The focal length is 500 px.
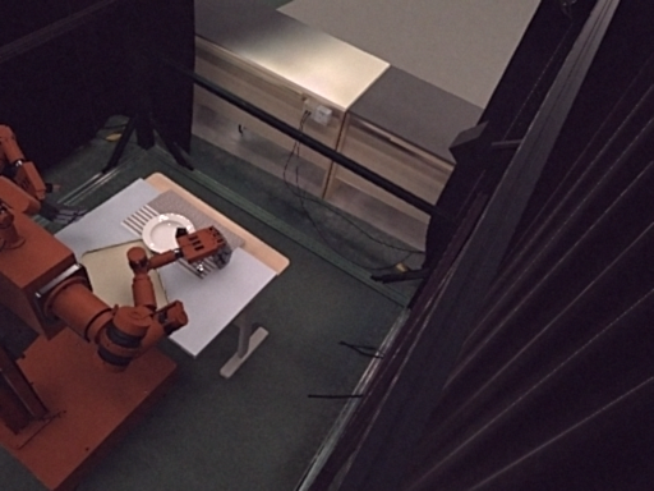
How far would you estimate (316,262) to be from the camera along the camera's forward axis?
9.931 ft

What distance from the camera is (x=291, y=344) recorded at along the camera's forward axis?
8.726 ft

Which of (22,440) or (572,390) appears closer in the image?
(572,390)

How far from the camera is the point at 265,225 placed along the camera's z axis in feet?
10.275

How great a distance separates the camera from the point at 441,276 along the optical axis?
182.3 cm

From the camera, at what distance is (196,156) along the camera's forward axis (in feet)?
11.133

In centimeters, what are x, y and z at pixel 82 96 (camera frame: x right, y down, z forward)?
(-149.3, -90.8, 305.1)

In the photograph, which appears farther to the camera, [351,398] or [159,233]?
[351,398]

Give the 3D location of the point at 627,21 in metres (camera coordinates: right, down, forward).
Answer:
(0.947, -0.706, 1.574)

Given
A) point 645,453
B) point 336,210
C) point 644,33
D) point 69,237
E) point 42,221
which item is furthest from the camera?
point 336,210

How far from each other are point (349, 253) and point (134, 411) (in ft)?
5.111

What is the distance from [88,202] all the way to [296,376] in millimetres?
1629

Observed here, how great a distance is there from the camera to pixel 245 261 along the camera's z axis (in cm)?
214.0

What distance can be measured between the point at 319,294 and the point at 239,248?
835 millimetres

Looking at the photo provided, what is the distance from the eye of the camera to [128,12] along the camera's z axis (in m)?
2.594

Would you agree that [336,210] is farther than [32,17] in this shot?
Yes

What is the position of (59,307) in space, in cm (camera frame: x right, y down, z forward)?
(-72.1, 16.7, 134.8)

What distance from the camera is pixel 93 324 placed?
1.327 metres

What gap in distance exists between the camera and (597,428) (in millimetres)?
765

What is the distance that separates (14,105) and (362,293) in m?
2.157

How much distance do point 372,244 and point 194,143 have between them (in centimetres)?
142.1

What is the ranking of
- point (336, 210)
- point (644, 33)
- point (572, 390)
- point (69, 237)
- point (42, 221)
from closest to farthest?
point (572, 390), point (644, 33), point (69, 237), point (42, 221), point (336, 210)

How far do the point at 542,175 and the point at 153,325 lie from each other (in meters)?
1.590
